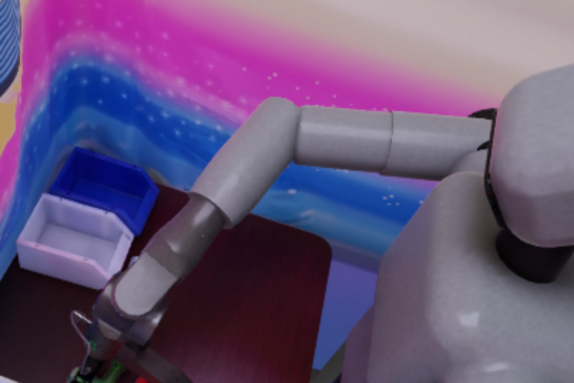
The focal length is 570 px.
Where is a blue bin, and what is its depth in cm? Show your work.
Location: (84, 170)
Edges: (64, 165), (152, 208)
Size in pixels = √((152 − 64)² + (208 − 165)²) = 98 px
Actual size ≈ 18.8 cm
Depth = focal length × actual size / size in pixels = 570 × 18.8 / 98 = 109.3 cm
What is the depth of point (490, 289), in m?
0.562
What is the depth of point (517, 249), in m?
0.562
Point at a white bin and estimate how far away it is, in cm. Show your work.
Location: (70, 229)
Edges: (24, 227), (125, 257)
Size in pixels = √((125 − 24)² + (257 − 227)²) = 105 px
Actual size ≈ 18.5 cm
Depth = focal length × actual size / size in pixels = 570 × 18.5 / 105 = 100.4 cm
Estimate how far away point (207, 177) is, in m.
0.748
